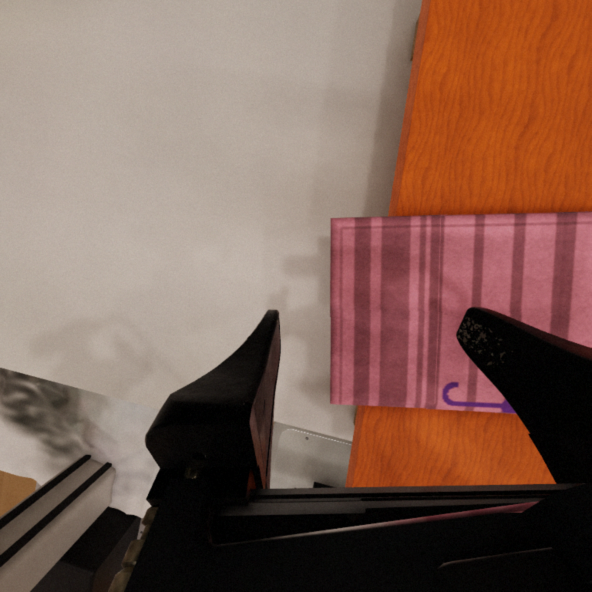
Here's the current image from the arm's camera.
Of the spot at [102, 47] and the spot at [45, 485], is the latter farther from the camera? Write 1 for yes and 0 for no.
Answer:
1
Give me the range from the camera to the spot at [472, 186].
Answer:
154 mm
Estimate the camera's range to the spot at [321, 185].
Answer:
257 mm
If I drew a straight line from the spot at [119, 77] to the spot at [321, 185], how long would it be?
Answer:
287 mm
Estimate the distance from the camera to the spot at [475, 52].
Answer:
148 mm
